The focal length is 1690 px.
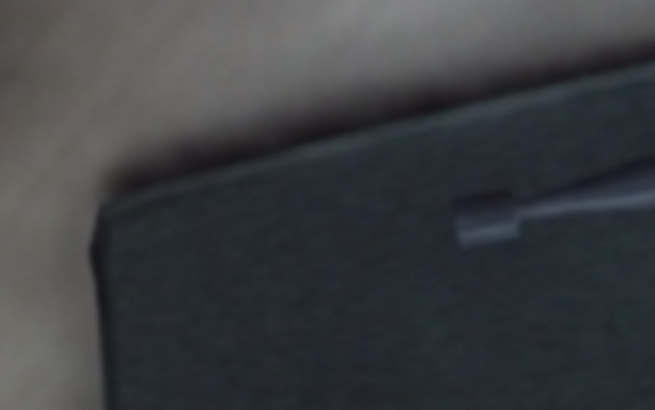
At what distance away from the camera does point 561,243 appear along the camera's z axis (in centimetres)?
10.9

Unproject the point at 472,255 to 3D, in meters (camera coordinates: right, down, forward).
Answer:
(0.009, 0.003, 0.109)

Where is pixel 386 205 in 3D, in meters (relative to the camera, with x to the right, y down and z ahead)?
(0.004, 0.000, 0.108)

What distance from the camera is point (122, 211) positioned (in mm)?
108

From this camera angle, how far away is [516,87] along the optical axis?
0.11 metres

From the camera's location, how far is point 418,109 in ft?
0.36

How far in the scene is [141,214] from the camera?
10.8 cm

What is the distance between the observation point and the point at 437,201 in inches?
4.23

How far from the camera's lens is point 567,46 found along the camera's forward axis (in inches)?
4.30

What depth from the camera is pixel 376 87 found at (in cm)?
11.0

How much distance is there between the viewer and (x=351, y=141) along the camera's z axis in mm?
107
